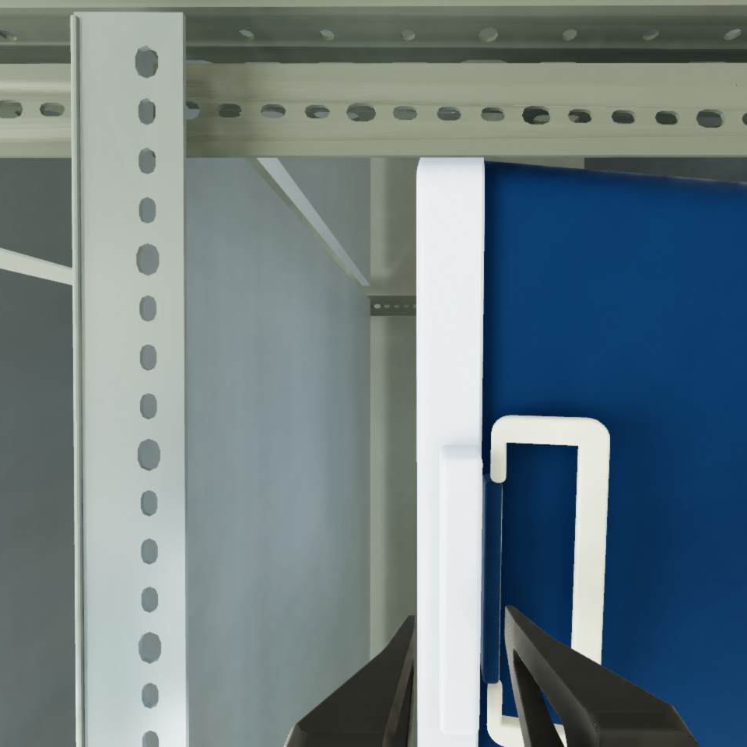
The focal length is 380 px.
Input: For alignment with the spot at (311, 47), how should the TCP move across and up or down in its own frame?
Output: left 7.0 cm and up 25.3 cm
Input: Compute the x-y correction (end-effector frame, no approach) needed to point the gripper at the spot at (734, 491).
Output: right 14.4 cm and up 3.3 cm
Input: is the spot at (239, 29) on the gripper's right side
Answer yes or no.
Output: no
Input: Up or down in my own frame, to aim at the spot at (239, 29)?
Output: up
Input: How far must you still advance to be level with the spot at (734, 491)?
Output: 5.2 cm
